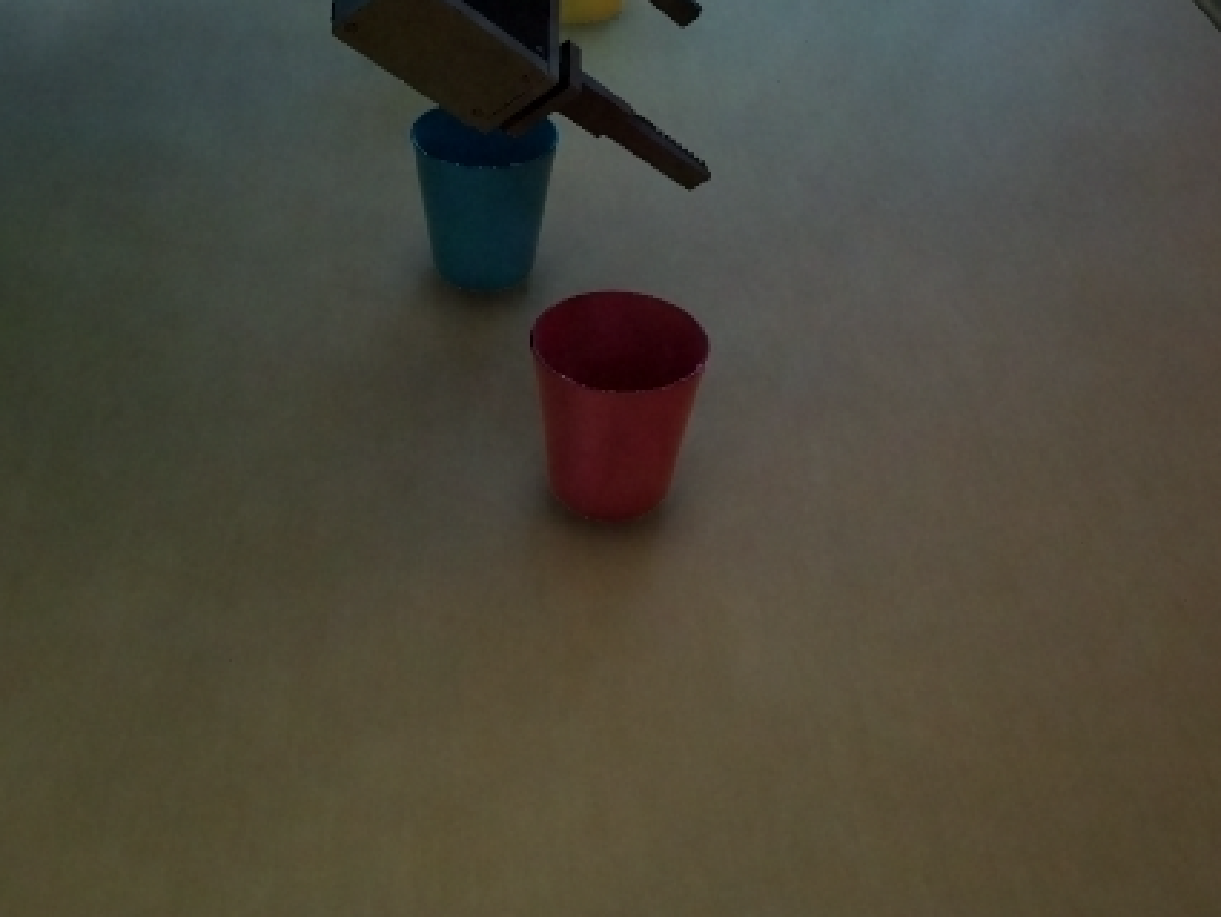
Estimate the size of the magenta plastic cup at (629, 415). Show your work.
Real size ≈ 10.0 cm
Edges: (613, 292), (642, 515)
Size in the image = √((642 − 613)² + (515 − 292)²) = 225 px
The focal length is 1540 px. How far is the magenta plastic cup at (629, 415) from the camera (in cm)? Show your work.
Distance = focal length × real size / size in the image = 1540 × 10.0 / 225 = 68.4 cm
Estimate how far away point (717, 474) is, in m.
0.721
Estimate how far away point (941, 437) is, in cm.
75.1
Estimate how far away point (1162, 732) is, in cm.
60.9
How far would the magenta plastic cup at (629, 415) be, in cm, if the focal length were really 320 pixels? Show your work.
Distance = focal length × real size / size in the image = 320 × 10.0 / 225 = 14.2 cm
